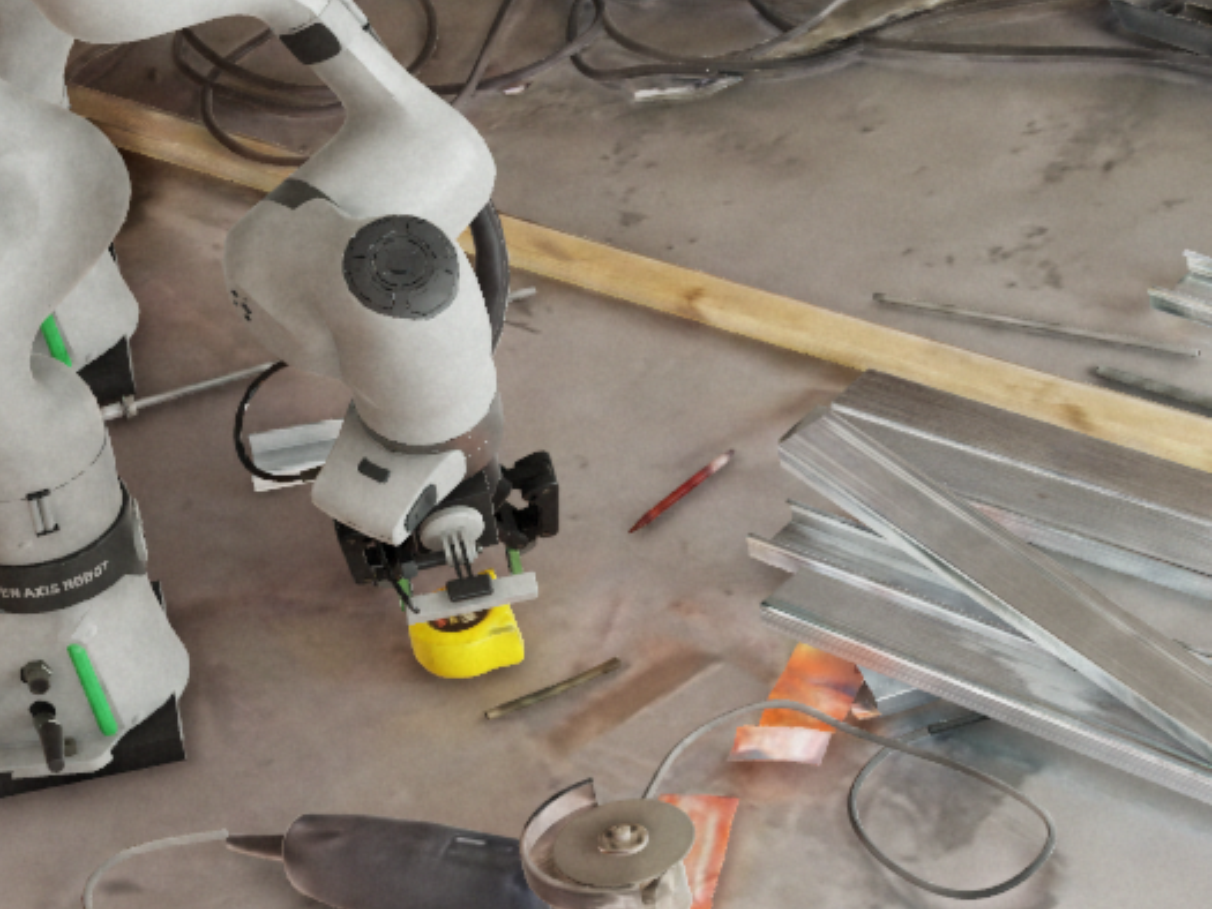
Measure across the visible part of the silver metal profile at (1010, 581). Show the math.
Physical span: about 5.0 cm
Edge pixels: (990, 610), (1033, 548)
Span in the image = sqrt((1033 - 990)^2 + (610 - 548)^2) = 75 px
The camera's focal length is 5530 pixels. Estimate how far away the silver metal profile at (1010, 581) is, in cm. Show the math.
Distance = focal length * physical span / span in the image = 5530 * 5.0 / 75 = 368.7 cm
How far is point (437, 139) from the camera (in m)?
3.323
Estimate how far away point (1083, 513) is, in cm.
355.5
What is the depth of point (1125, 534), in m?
3.530
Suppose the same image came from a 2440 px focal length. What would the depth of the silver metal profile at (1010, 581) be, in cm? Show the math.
Distance = focal length * physical span / span in the image = 2440 * 5.0 / 75 = 162.7 cm
